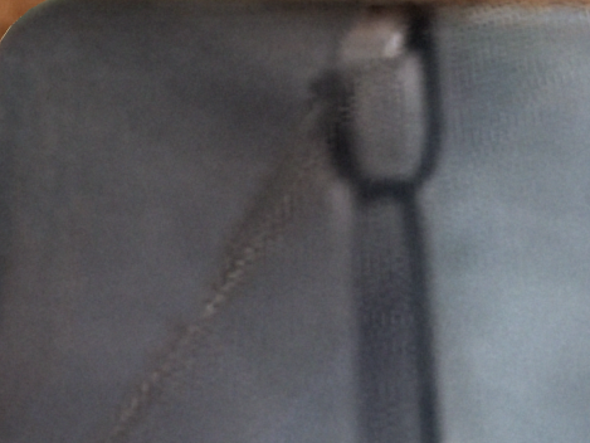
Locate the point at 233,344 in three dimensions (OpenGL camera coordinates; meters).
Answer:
(-0.005, -0.011, -0.075)

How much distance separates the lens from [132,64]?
87 mm

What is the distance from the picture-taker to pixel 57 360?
75 mm

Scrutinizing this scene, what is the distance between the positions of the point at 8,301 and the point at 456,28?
0.050 m

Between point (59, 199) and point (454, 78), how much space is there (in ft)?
0.129

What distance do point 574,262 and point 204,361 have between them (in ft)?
0.111

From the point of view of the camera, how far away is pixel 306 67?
3.39 inches

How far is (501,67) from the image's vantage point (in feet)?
0.281

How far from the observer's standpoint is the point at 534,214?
7.9 cm

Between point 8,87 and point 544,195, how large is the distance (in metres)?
0.053

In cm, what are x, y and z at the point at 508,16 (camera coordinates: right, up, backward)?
(2.2, 2.1, -8.8)

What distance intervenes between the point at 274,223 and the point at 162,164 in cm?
1.2

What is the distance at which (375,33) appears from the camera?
3.45 inches

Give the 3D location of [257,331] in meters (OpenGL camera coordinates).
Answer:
(-0.003, -0.010, -0.076)

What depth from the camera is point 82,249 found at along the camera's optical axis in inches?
3.12

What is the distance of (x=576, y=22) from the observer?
8.8 centimetres

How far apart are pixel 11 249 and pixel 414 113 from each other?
3.9 centimetres

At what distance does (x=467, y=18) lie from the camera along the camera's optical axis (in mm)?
88
